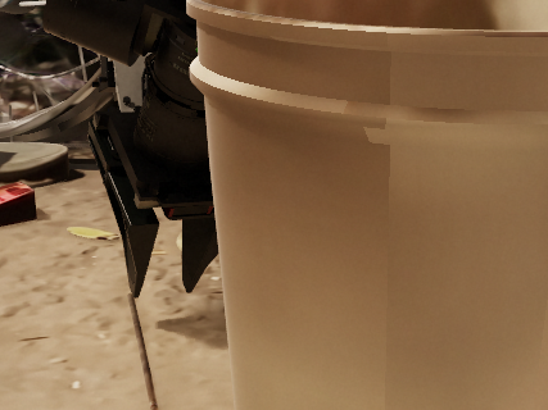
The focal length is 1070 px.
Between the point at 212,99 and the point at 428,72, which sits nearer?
the point at 428,72

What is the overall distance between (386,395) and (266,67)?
137 mm

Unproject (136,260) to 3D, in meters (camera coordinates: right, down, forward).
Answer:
(-0.093, 0.038, 0.722)

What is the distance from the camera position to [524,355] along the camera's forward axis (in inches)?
15.98

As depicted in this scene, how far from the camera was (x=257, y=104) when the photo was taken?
0.408m

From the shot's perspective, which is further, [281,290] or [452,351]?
[281,290]

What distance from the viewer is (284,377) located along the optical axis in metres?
0.451

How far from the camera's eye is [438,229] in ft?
1.282

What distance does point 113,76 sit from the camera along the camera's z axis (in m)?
0.774

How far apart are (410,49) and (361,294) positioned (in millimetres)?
99

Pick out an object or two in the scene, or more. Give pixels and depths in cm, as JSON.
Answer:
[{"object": "thin brown rod", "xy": [148, 372], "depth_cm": 68.3}, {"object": "yellow leaf", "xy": [89, 232], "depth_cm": 96.2}]

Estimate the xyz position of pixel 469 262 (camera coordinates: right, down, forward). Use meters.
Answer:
(0.071, 0.021, 0.393)

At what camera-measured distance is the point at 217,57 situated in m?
0.434

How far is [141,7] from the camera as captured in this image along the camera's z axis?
651mm

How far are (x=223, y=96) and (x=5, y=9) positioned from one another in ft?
2.893

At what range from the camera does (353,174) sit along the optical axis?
39.6 cm

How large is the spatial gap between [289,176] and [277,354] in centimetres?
8.3

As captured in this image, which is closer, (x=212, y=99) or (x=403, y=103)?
(x=403, y=103)
